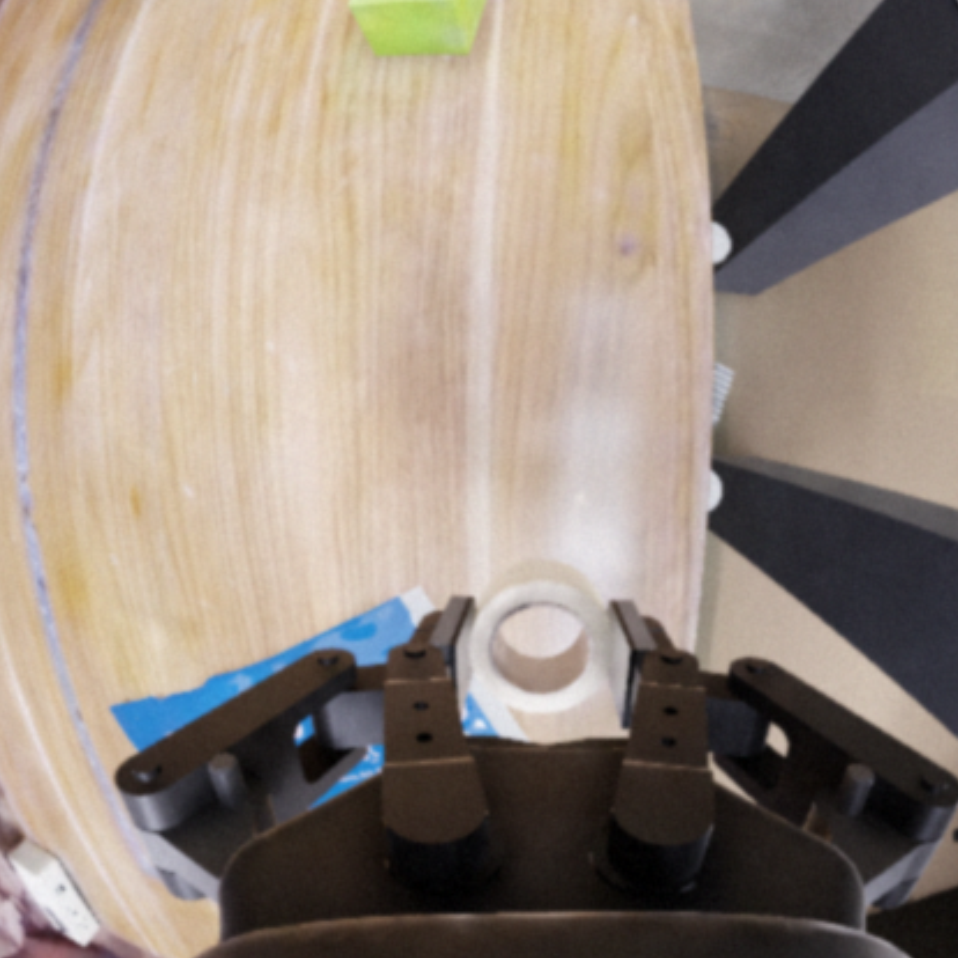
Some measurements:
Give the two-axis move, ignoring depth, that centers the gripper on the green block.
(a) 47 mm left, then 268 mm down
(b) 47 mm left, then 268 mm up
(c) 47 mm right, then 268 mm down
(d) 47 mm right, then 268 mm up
b
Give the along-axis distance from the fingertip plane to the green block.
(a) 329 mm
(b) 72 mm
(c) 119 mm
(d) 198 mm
b
